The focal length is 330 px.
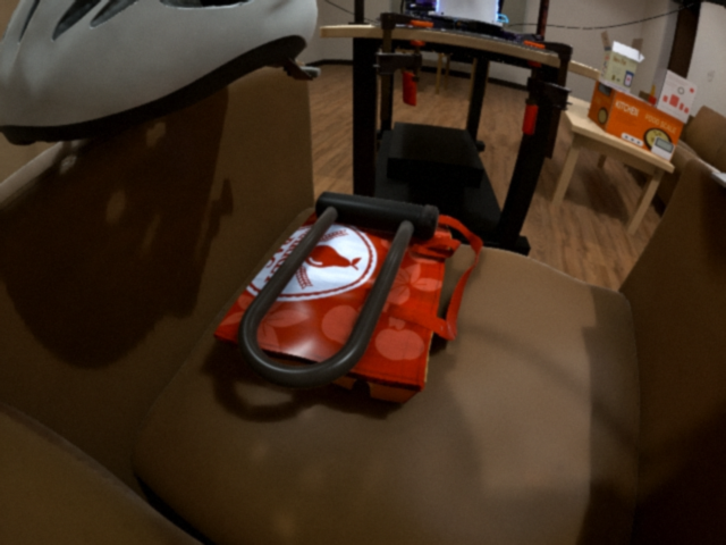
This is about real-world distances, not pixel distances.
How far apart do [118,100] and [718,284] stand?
48.5 centimetres

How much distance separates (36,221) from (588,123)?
72.59 inches

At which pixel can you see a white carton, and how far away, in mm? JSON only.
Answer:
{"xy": [673, 91], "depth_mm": 821}

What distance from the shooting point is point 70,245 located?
0.183 metres

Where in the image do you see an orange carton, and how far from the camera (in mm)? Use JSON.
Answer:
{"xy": [651, 134], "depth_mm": 1006}

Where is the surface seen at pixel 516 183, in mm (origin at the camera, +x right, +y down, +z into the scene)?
(448, -259, 854)

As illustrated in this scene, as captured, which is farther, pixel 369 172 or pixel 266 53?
pixel 369 172

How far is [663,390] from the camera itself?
0.244 meters

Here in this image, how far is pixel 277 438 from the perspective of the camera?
259 mm

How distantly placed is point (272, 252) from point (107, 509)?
37.9 centimetres

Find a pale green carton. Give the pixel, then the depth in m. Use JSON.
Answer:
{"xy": [624, 73], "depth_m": 0.960}

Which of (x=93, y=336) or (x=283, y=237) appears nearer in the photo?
(x=93, y=336)

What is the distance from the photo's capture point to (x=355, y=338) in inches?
10.15

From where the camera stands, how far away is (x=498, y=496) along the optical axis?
0.227 metres

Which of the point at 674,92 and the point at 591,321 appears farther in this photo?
the point at 674,92

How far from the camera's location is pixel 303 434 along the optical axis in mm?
262

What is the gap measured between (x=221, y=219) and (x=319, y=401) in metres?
0.233

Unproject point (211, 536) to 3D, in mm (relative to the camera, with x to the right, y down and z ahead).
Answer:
(-145, 252, 216)

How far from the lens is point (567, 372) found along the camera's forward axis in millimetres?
306

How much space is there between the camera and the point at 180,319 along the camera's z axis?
333 mm

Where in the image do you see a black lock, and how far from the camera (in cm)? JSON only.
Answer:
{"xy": [346, 209], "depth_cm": 40.5}
